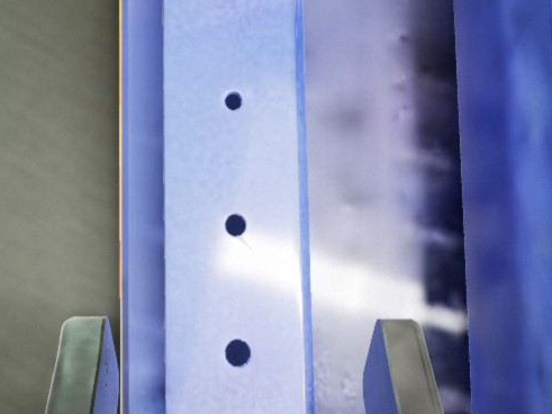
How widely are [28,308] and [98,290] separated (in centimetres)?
2.0

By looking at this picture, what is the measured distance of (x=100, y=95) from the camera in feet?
0.681

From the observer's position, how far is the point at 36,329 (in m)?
0.199

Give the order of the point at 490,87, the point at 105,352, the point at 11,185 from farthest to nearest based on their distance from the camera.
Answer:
1. the point at 11,185
2. the point at 490,87
3. the point at 105,352

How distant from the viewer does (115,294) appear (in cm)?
20.2

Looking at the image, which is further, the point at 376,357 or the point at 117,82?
the point at 117,82

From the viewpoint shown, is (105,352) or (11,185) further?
(11,185)

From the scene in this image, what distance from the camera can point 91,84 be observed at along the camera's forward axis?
0.208 m

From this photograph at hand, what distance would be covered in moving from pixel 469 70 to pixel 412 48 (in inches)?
1.71

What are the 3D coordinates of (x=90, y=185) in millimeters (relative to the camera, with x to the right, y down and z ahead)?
(-52, -6, 205)

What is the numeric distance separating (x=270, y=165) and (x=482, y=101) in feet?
0.203

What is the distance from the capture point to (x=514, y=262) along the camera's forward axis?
0.151 meters

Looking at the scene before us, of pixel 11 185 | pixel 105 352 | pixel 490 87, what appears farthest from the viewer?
pixel 11 185

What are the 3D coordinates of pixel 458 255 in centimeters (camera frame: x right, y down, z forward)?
(5.0, 1.4, 20.9)

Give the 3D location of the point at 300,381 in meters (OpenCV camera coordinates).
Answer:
(0.004, 0.029, 0.124)

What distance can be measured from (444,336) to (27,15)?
0.148 metres

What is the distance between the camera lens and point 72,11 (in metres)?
0.210

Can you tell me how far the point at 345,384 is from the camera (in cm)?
20.2

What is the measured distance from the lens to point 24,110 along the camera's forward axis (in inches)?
8.08

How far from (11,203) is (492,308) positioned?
12.9 cm

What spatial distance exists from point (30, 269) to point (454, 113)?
126 millimetres

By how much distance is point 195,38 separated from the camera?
0.129 m

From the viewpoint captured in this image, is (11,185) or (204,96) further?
(11,185)
